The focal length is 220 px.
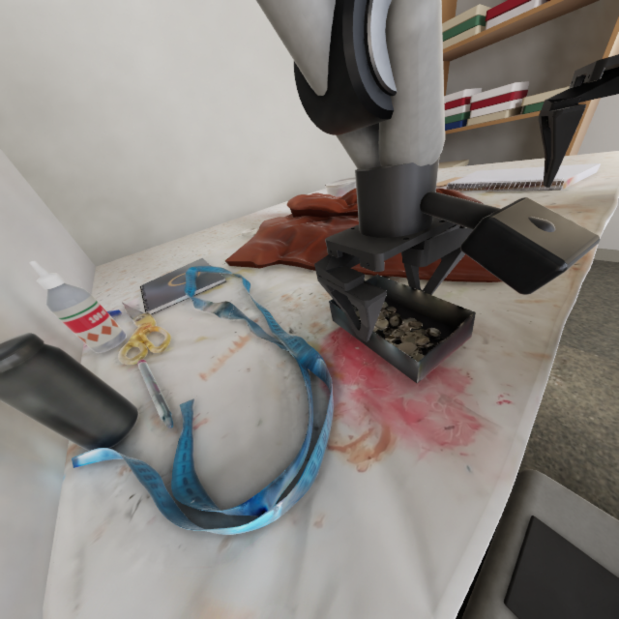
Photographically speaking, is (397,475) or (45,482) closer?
(397,475)

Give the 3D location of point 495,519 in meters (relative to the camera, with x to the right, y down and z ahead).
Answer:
(0.109, 0.124, 0.129)

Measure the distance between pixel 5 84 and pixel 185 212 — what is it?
1.652ft

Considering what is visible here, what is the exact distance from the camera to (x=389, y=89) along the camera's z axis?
106 millimetres

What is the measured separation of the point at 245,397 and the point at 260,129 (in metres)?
1.270

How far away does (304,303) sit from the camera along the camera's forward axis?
0.352 meters

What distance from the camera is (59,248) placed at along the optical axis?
1.904ft

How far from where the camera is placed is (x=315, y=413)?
200 millimetres

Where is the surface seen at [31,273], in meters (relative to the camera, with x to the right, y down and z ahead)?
(-0.464, -0.060, 0.367)

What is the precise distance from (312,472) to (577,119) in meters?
0.389

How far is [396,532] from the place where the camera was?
13.1 centimetres

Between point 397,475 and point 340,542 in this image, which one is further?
point 397,475

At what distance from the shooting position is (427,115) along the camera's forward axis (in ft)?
0.378

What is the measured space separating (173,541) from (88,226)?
1066 millimetres

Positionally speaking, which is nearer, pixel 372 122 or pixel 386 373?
pixel 372 122

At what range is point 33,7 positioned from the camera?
1.954ft

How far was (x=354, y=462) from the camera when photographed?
163 mm
